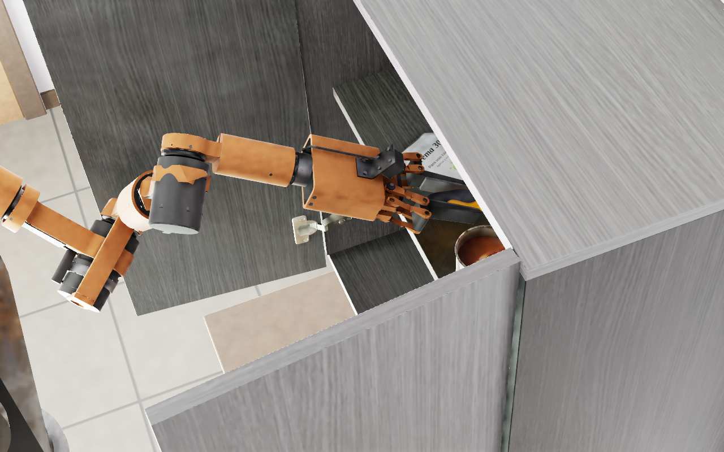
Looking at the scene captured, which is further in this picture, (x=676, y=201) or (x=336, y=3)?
(x=336, y=3)

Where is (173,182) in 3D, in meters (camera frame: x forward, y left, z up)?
(1.131, 0.192, 0.045)

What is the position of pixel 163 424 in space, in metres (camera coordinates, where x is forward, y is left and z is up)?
(0.768, 0.137, -0.138)

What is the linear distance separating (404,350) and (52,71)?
0.649 metres

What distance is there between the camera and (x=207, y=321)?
210.2 centimetres

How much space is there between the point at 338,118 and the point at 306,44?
14.8cm

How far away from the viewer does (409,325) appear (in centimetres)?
82.7

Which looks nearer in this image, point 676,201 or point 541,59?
point 676,201

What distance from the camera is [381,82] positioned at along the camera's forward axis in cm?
145.2

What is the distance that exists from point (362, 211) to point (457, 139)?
302 millimetres

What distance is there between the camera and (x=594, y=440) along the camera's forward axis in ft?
3.661

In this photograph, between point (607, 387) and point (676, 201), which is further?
point (607, 387)

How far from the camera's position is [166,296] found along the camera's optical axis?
165.8 centimetres

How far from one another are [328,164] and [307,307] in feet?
3.089

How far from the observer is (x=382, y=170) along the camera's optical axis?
119.9 cm

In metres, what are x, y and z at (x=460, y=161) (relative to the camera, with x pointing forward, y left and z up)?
(0.902, -0.080, 0.052)

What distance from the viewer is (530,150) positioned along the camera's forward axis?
0.905 m

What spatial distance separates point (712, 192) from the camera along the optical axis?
0.867m

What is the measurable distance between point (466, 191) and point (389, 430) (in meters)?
0.402

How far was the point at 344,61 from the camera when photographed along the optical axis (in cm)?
142.6

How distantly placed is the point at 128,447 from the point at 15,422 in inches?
74.22

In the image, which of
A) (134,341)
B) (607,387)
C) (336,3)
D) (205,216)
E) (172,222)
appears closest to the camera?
(607,387)

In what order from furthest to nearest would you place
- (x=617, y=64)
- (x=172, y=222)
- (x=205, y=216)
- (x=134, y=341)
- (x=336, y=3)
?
(x=134, y=341) > (x=205, y=216) > (x=336, y=3) > (x=172, y=222) > (x=617, y=64)
